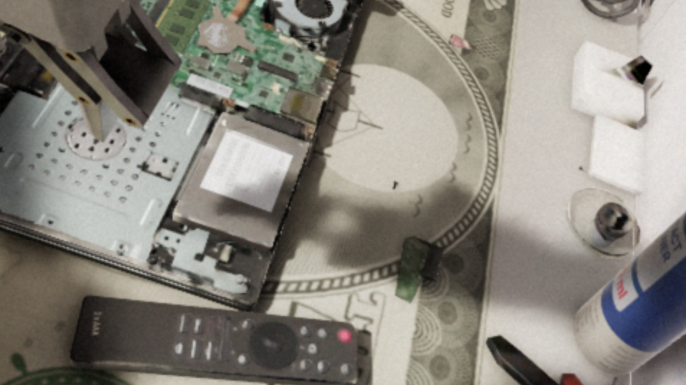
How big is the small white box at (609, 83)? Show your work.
True span ~ 6.9 cm
Opposite edges: (573, 74), (644, 93)
Span in the image = sqrt((644 - 573)**2 + (93 - 74)**2) = 73 px
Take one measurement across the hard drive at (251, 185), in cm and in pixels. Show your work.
True span ~ 7.0 cm
Opposite edges: (196, 165), (289, 199)
Span in the image = sqrt((289 - 196)**2 + (199 - 165)**2) = 99 px
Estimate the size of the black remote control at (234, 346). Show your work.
True span ~ 17.4 cm
Opposite edges: (74, 330), (357, 360)
Span in the image = sqrt((357 - 74)**2 + (360 - 330)**2) = 285 px
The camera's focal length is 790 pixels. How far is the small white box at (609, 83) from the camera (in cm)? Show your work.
Depth = focal length * true span / span in the image = 790 * 6.9 / 73 = 74.7 cm
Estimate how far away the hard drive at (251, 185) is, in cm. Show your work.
Depth = focal length * true span / span in the image = 790 * 7.0 / 99 = 55.9 cm
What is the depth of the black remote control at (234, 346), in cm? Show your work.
Depth = focal length * true span / span in the image = 790 * 17.4 / 285 = 48.2 cm
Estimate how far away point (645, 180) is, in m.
0.706
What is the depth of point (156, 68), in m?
0.317
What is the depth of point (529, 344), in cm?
57.8
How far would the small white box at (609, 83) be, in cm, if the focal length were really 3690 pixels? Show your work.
Depth = focal length * true span / span in the image = 3690 * 6.9 / 73 = 348.8 cm
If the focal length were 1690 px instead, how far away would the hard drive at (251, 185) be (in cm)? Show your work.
Depth = focal length * true span / span in the image = 1690 * 7.0 / 99 = 119.5 cm
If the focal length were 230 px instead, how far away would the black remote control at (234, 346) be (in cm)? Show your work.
Depth = focal length * true span / span in the image = 230 * 17.4 / 285 = 14.0 cm
